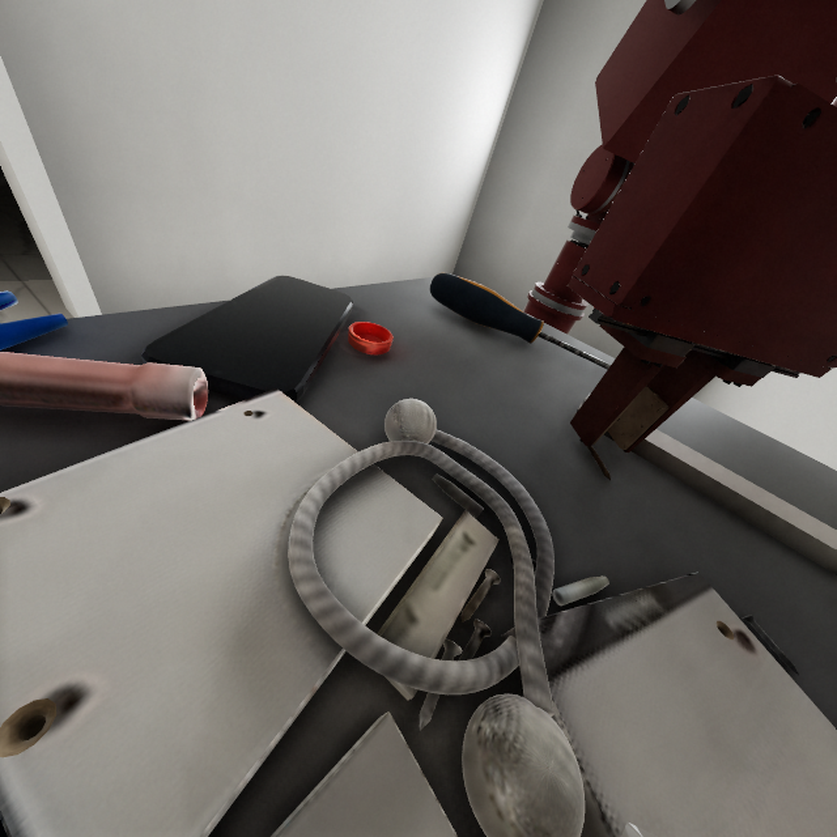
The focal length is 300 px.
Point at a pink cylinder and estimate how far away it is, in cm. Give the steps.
Location: (127, 391)
Endpoints: (101, 411), (105, 362)
Span in the image = sqrt((105 - 101)^2 + (411 - 362)^2) = 49 px
Real span: about 2.0 cm
Depth = focal length * real span / span in the image = 300 * 2.0 / 49 = 12.2 cm
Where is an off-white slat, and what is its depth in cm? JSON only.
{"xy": [799, 534], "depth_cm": 19.2}
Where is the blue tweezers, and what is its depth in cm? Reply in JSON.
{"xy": [43, 324], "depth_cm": 15.1}
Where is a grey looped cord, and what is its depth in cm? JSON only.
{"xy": [510, 746], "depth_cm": 6.9}
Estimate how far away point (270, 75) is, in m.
1.268
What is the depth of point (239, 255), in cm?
156.9
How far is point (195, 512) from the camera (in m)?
0.100
